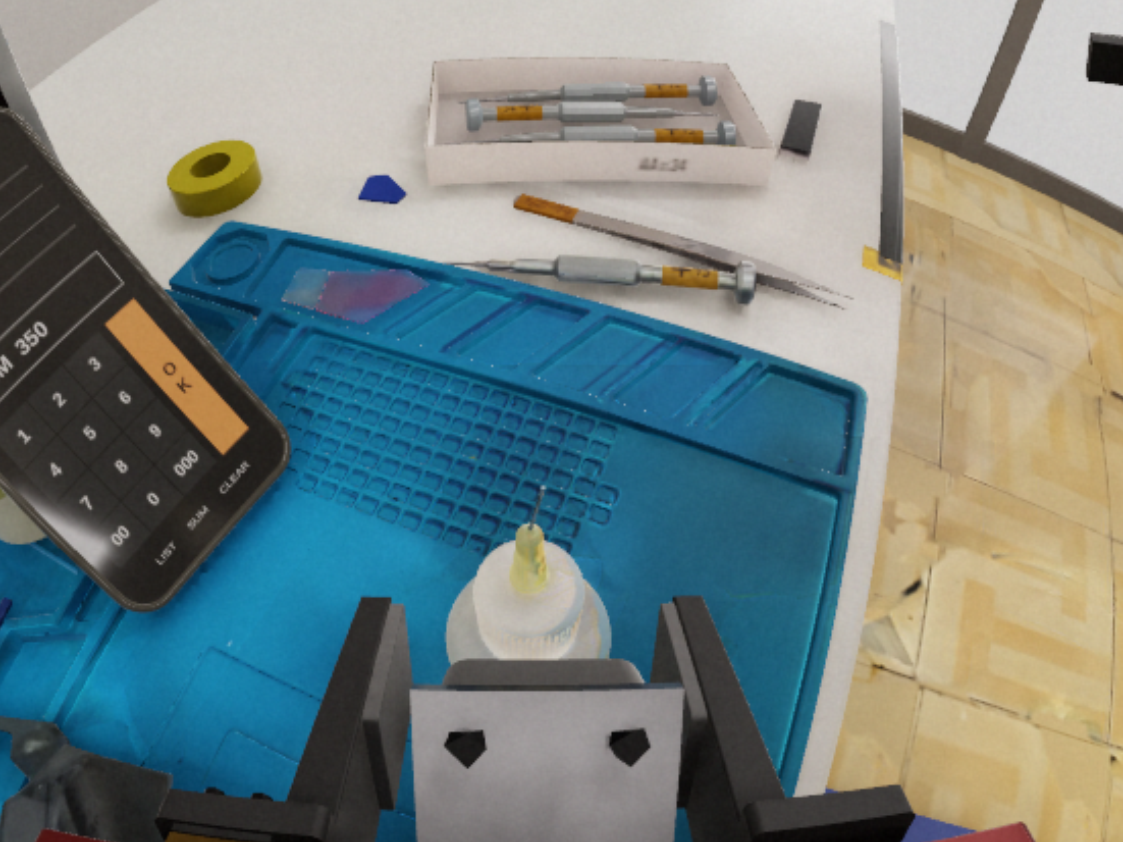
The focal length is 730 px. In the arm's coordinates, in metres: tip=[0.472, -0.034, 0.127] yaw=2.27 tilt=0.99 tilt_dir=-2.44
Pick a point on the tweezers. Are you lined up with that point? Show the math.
Tweezers: pixel (789, 278)
Spot straight below the gripper: (530, 701)
Offset right in the picture ≈ 0.111 m
Offset up in the picture ≈ 0.172 m
Picture right, in the arm's axes = (cos(yaw), sin(yaw)) = (cos(2.27), sin(2.27)) = (-0.644, 0.765)
Picture up, in the arm's axes = (-sin(yaw), cos(yaw)) = (-0.765, -0.644)
Move = offset right * picture right + offset up * picture up = 0.111 * (-0.644, 0.765) + 0.172 * (-0.765, -0.644) = (-0.203, -0.026) m
Target = tip + move = (0.472, -0.034) + (-0.203, -0.026) = (0.269, -0.060) m
Length of the move = sqrt((-0.203)^2 + (-0.026)^2) = 0.205 m
Lined up (within 0.02 m)? 0.205 >= 0.02, so no
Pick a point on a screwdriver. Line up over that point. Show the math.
Screwdriver: pixel (583, 111)
Spot straight below the gripper: (530, 701)
Offset right in the picture ≈ 0.029 m
Offset up in the picture ≈ 0.294 m
Picture right, in the arm's axes = (cos(yaw), sin(yaw)) = (cos(2.27), sin(2.27)) = (-0.644, 0.765)
Picture up, in the arm's axes = (-sin(yaw), cos(yaw)) = (-0.765, -0.644)
Move = offset right * picture right + offset up * picture up = 0.029 * (-0.644, 0.765) + 0.294 * (-0.765, -0.644) = (-0.244, -0.167) m
Target = tip + move = (0.472, -0.034) + (-0.244, -0.167) = (0.228, -0.201) m
Length of the move = sqrt((-0.244)^2 + (-0.167)^2) = 0.296 m
Lined up to begin with (within 0.02 m)? 0.296 >= 0.02, so no
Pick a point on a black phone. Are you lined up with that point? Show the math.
Black phone: pixel (39, 359)
Spot straight below the gripper: (530, 701)
Offset right in the picture ≈ -0.146 m
Offset up in the picture ≈ 0.076 m
Picture right, in the arm's axes = (cos(yaw), sin(yaw)) = (cos(2.27), sin(2.27)) = (-0.644, 0.765)
Picture up, in the arm's axes = (-sin(yaw), cos(yaw)) = (-0.765, -0.644)
Move = offset right * picture right + offset up * picture up = -0.146 * (-0.644, 0.765) + 0.076 * (-0.765, -0.644) = (0.036, -0.161) m
Target = tip + move = (0.472, -0.034) + (0.036, -0.161) = (0.508, -0.195) m
Length of the move = sqrt(0.036^2 + (-0.161)^2) = 0.165 m
Lined up (within 0.02 m)? 0.165 >= 0.02, so no
